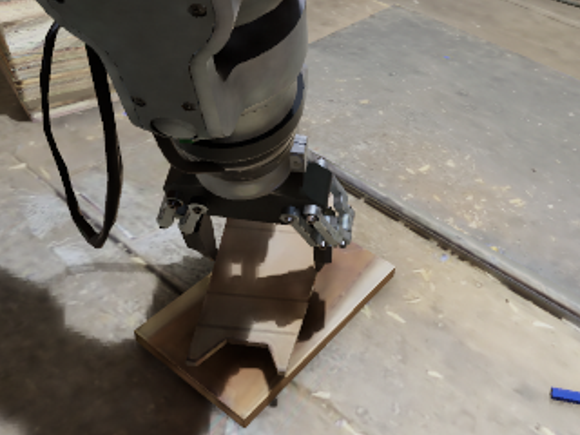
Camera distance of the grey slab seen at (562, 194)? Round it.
about 56 cm
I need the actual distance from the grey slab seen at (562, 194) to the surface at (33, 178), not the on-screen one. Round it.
about 47 cm
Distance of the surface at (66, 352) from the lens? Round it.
about 46 cm
